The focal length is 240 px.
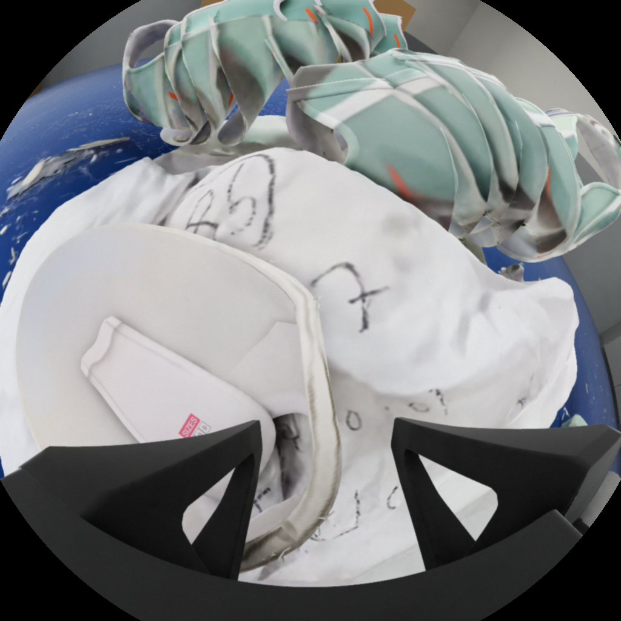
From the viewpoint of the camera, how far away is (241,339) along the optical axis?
15.4cm

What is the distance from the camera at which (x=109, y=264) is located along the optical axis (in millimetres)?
147

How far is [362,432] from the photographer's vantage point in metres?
0.146

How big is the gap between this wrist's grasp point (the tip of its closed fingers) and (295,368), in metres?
0.061

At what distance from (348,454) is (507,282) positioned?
17.7cm

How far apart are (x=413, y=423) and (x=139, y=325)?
185 mm

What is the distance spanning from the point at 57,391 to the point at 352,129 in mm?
297

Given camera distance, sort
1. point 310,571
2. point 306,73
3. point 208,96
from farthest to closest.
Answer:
point 208,96 > point 306,73 > point 310,571

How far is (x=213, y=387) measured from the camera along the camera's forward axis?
15.1cm

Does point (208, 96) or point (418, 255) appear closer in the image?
point (418, 255)

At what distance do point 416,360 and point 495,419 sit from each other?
0.083 metres

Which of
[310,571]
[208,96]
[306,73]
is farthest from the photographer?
[208,96]

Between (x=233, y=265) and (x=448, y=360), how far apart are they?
137 mm

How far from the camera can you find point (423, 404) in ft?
0.411

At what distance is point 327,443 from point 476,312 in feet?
0.410

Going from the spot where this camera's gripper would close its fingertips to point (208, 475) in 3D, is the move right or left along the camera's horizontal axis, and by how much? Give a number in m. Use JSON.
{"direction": "left", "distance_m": 0.028}

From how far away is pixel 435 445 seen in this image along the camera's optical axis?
5.3cm

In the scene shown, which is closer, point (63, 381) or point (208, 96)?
point (63, 381)

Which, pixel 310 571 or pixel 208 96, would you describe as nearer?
pixel 310 571

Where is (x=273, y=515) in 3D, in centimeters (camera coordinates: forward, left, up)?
(9.6, 2.0, -10.9)

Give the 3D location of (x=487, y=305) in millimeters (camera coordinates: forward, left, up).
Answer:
(138, -122, 3)

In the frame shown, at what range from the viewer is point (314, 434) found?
7.3 cm

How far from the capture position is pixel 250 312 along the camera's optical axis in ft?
0.484

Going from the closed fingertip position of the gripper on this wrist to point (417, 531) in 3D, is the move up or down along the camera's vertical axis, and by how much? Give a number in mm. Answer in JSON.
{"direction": "down", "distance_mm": 22}

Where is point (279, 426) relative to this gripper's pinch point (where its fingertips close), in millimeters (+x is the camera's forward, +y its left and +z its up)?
(90, 31, -42)

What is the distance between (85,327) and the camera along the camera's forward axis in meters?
0.138

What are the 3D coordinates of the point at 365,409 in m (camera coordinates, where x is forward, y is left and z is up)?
(0.141, -0.035, -0.062)
